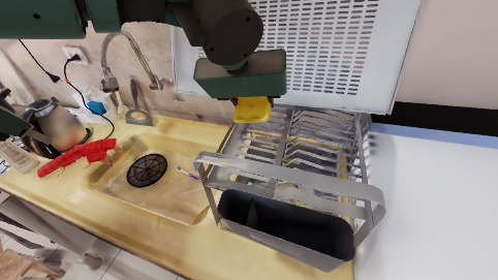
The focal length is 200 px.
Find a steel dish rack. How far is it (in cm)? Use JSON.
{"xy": [314, 180], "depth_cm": 29.2}
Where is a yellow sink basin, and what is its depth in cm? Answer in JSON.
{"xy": [128, 140], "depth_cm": 91.9}
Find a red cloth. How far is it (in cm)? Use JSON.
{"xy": [90, 149], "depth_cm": 82.6}
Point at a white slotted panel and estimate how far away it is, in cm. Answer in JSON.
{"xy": [392, 42], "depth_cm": 43.0}
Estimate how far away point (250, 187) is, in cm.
40.5
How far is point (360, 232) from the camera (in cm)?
35.2
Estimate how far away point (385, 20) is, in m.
0.42
